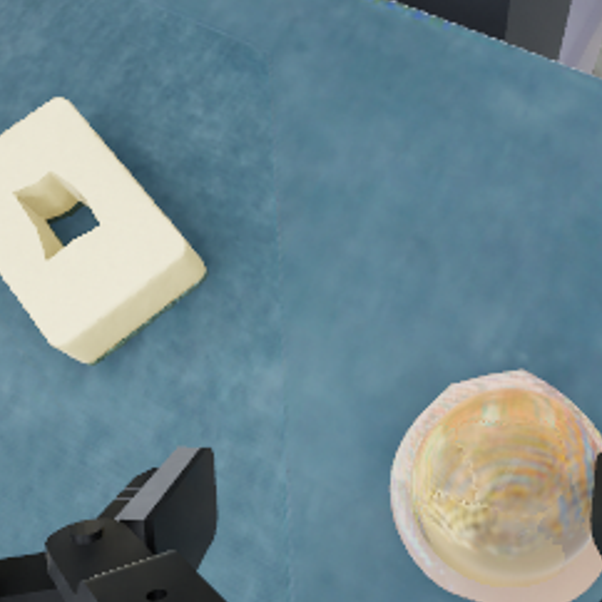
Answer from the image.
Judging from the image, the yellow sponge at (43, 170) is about 11.3 centimetres long.
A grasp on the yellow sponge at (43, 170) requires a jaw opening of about 6.9 centimetres.
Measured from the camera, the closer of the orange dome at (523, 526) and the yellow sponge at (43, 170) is the orange dome.
